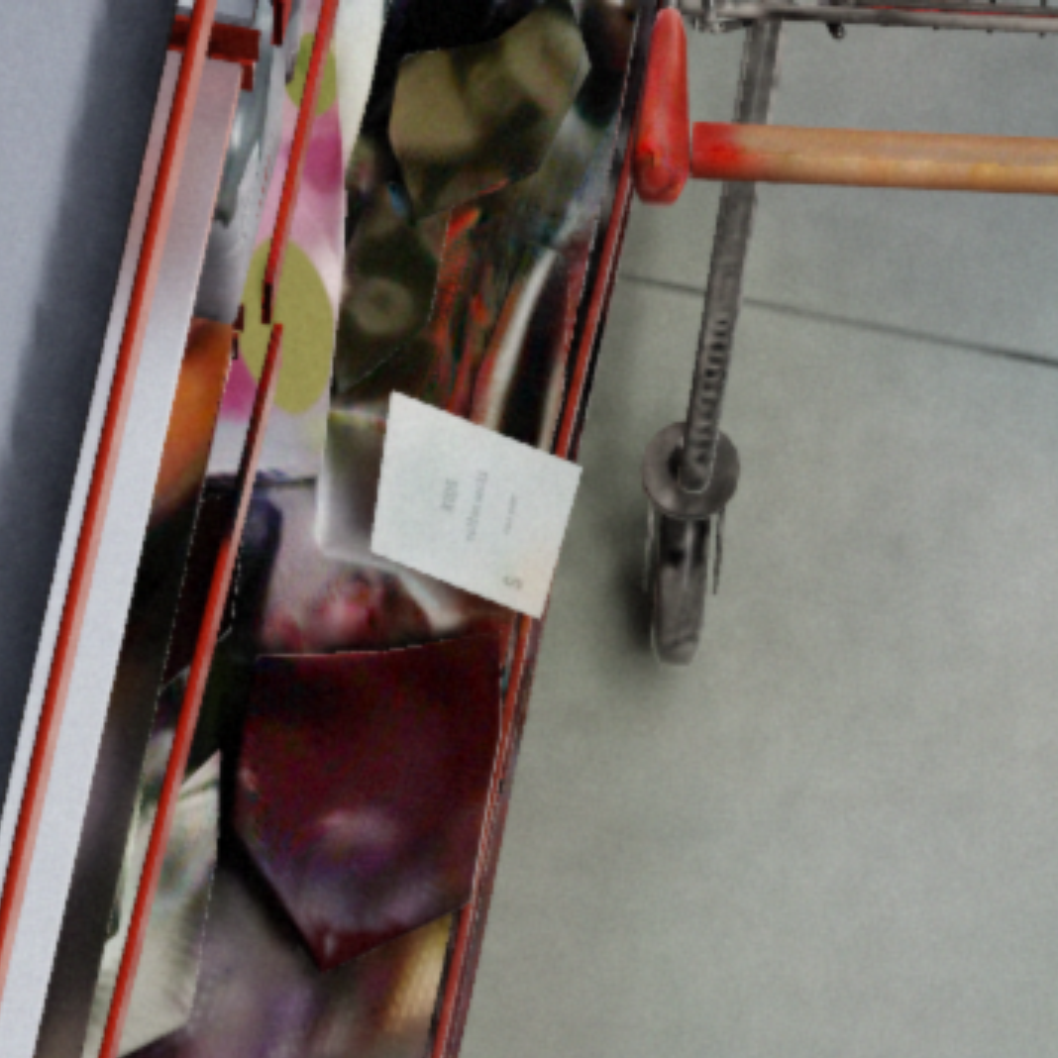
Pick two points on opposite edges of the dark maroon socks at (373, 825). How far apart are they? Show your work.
True size: about 12.2 cm
Edges: (356, 653), (385, 944)
Apparent size = sqrt((385 - 356)^2 + (944 - 653)^2) = 292 px
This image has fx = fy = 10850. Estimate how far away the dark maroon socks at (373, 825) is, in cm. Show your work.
Distance from the camera = focal length * true size / apparent size = 10850 * 12.2 / 292 = 453.3 cm
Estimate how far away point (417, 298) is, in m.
4.537
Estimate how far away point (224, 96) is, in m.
3.971
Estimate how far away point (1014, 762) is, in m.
5.329
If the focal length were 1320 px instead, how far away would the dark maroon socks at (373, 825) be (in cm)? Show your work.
Distance from the camera = focal length * true size / apparent size = 1320 * 12.2 / 292 = 55.2 cm
